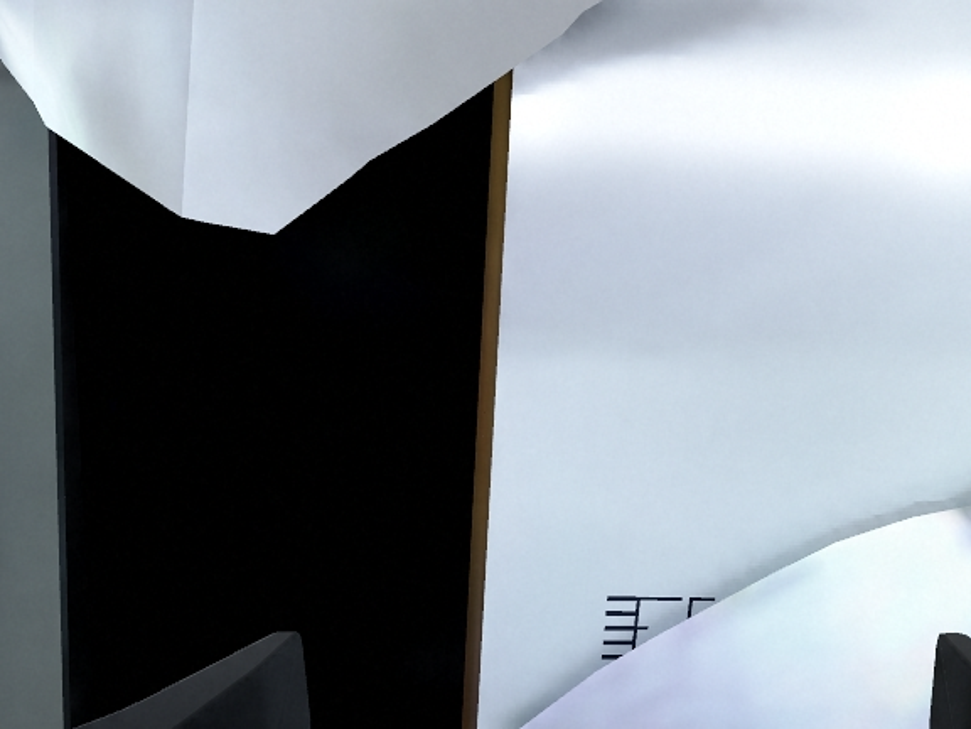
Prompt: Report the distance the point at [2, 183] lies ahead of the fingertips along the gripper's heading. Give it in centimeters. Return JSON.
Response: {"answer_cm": 36.3}

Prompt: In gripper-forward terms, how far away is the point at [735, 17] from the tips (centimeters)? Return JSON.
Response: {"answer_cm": 10.0}

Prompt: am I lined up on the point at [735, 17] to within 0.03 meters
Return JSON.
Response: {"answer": false}

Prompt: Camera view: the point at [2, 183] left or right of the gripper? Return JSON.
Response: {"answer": "left"}

